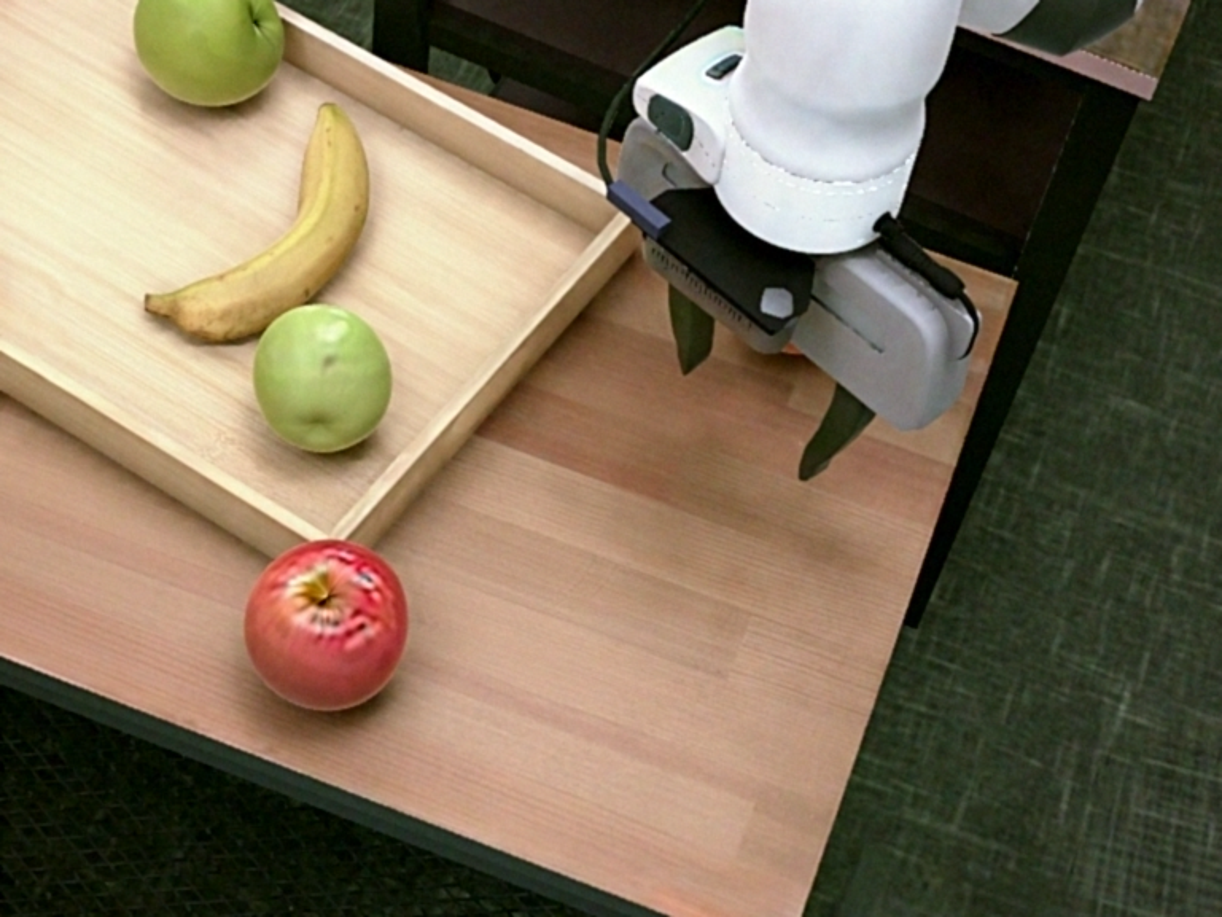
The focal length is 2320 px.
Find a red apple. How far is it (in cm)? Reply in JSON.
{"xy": [304, 640], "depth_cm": 104.9}
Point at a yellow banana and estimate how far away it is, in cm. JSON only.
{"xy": [334, 179], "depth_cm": 125.4}
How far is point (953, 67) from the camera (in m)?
1.53
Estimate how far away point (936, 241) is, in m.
1.47
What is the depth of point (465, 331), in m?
1.25
